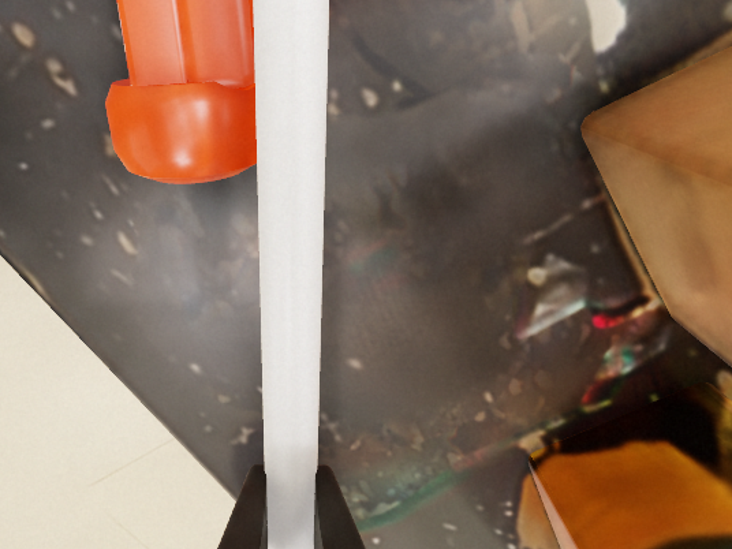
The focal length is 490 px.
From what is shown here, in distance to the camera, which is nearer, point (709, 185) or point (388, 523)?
point (709, 185)

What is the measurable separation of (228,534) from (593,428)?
0.148m

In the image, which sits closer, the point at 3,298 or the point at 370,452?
the point at 370,452

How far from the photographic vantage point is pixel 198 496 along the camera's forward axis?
1.204 metres

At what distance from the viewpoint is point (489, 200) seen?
0.149 meters

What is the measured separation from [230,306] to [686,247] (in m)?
0.121

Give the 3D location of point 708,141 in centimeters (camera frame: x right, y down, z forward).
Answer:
(6.5, -2.7, 10.6)

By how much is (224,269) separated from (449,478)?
116 millimetres

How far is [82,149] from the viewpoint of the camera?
124mm

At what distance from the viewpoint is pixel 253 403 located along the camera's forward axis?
173mm

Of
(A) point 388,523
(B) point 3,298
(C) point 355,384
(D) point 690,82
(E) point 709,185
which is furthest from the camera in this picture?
(B) point 3,298

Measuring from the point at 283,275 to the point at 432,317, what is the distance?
0.316ft

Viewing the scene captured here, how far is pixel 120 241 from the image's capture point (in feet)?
0.454

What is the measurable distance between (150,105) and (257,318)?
8.2cm

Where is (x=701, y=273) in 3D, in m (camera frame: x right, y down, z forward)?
(0.076, -0.002, 0.131)

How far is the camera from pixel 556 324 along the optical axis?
173 mm

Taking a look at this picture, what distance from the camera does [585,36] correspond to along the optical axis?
13.0 centimetres

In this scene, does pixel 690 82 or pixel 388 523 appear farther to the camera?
pixel 388 523

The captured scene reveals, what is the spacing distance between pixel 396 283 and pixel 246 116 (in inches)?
2.97

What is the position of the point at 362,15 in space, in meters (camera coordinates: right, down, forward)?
(-0.002, -0.067, 0.119)

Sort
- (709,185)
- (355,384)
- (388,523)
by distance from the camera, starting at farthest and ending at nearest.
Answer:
(388,523), (355,384), (709,185)

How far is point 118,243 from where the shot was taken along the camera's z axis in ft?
0.455

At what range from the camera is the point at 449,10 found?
0.400ft
